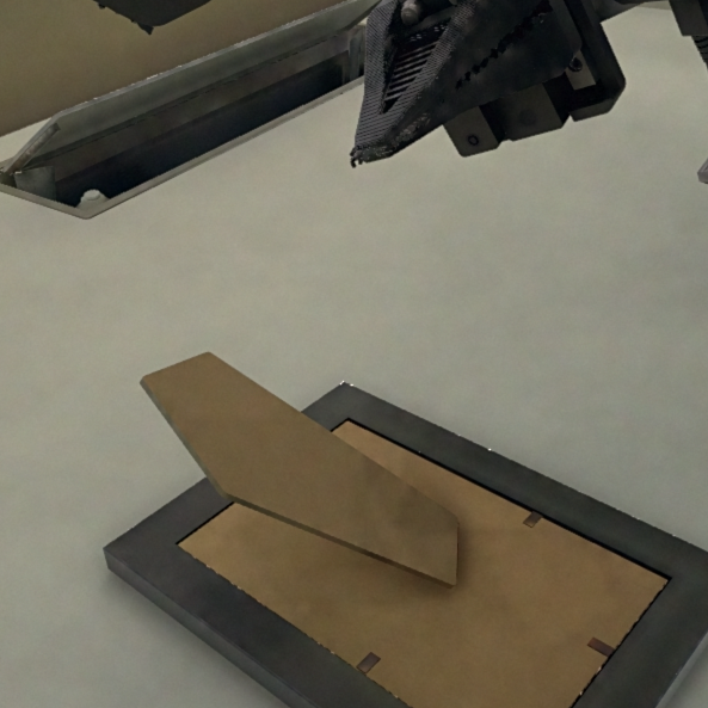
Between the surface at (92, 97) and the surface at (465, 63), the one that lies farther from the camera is the surface at (92, 97).
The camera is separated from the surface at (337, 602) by 12.7 inches.
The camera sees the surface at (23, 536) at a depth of 14.6 inches.
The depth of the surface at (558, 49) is 12.5 inches.
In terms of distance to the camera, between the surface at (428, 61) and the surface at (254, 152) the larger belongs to the surface at (254, 152).
